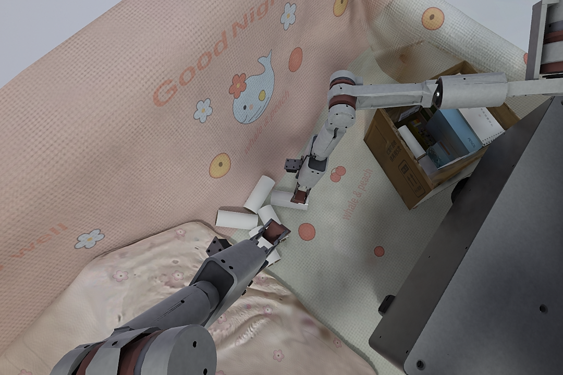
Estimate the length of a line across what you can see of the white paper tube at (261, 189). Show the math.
True size ≈ 10.8 cm
Opposite edges: (249, 211), (269, 177)
Size in pixels = sqrt((269 - 249)^2 + (211 - 177)^2) = 39 px
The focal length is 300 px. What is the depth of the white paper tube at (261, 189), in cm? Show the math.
Depth = focal length * true size / size in pixels = 300 * 10.8 / 39 = 83.1 cm
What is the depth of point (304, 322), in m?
0.712
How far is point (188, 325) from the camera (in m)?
0.190
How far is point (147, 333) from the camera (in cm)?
20.3
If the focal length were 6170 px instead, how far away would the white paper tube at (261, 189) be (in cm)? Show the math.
Depth = focal length * true size / size in pixels = 6170 * 10.8 / 39 = 1708.6 cm
